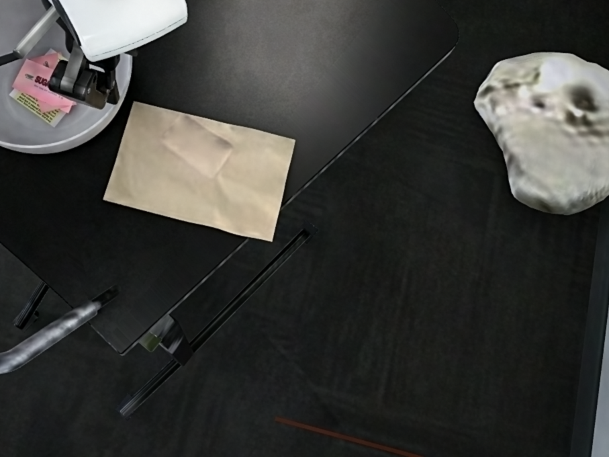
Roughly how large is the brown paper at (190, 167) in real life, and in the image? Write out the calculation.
Real span: about 16.4 cm
Edge pixels: (118, 149), (283, 191)
Apparent span = sqrt((283 - 118)^2 + (191 - 149)^2) = 170 px
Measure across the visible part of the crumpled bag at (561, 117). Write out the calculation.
Real span: about 38.1 cm
Edge pixels: (534, 53), (598, 202)
Apparent span = sqrt((598 - 534)^2 + (202 - 53)^2) = 162 px
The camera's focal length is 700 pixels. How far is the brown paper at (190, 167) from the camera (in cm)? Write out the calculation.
Depth = focal length * real span / apparent span = 700 * 16.4 / 170 = 67.5 cm
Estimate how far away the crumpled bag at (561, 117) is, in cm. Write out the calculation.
Depth = focal length * real span / apparent span = 700 * 38.1 / 162 = 164.6 cm
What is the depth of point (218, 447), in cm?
153.3
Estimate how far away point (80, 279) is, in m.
0.642
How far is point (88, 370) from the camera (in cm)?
156.5
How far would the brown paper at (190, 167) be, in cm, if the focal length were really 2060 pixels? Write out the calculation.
Depth = focal length * real span / apparent span = 2060 * 16.4 / 170 = 198.7 cm
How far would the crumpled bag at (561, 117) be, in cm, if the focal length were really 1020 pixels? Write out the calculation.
Depth = focal length * real span / apparent span = 1020 * 38.1 / 162 = 239.9 cm
